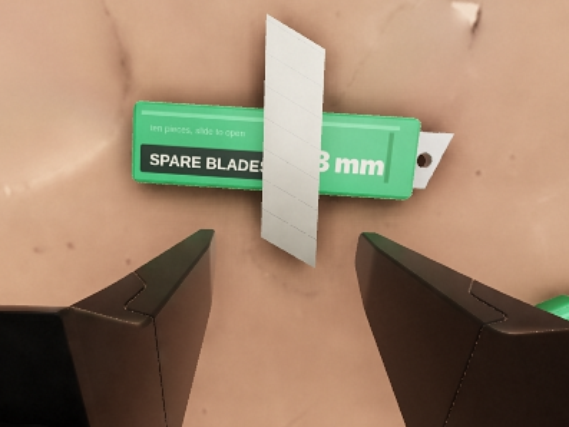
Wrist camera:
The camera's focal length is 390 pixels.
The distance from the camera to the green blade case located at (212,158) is 127 millimetres.
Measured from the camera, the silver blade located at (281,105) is 126 millimetres away.
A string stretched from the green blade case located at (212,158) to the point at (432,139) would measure 71 millimetres.
